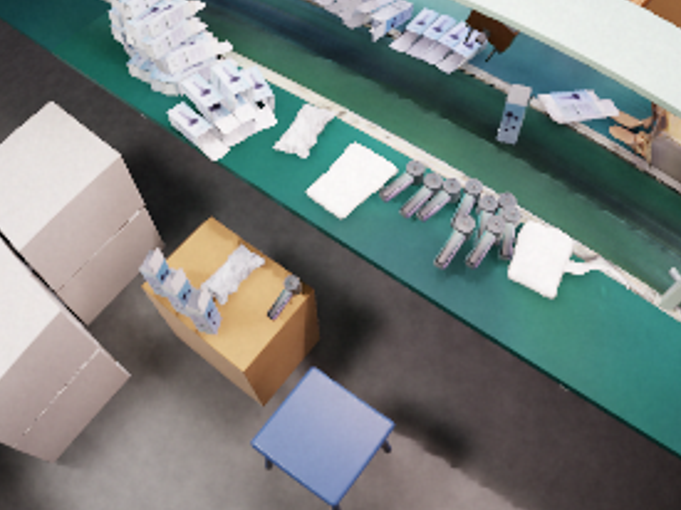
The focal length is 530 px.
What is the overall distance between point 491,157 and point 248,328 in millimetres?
886

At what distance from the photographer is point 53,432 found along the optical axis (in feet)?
5.384

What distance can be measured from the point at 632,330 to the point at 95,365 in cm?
167.9

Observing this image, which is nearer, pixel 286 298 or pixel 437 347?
pixel 286 298

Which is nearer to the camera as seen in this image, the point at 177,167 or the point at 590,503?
the point at 590,503

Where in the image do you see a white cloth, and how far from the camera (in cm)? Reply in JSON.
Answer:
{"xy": [548, 261], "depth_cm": 128.3}

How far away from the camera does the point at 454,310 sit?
4.096ft

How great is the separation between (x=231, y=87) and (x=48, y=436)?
1.353 metres

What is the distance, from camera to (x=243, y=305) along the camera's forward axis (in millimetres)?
1613

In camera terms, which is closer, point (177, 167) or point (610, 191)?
point (610, 191)

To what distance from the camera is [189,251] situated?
171.2 centimetres

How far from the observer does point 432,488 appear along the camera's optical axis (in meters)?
1.707

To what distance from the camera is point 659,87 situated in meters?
0.917

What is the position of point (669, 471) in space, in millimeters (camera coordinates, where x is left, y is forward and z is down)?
(-1273, 1674, 864)

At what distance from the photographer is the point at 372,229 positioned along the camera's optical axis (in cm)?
136.8

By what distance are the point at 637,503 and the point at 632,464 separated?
16.0cm

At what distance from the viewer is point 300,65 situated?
1707 millimetres

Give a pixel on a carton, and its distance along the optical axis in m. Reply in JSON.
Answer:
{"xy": [231, 75], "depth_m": 1.517}

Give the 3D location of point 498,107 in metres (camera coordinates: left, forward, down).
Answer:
(-0.506, 1.610, -0.477)
